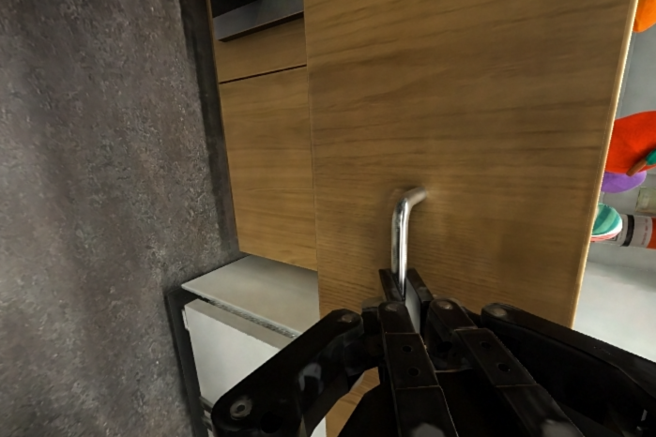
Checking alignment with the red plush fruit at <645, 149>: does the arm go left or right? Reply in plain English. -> Confirmed: right.
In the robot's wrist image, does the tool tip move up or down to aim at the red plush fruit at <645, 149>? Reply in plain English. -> Nudge it up.
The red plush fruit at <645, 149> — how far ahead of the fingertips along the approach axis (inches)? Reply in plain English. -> The red plush fruit at <645, 149> is 8.1 in ahead.
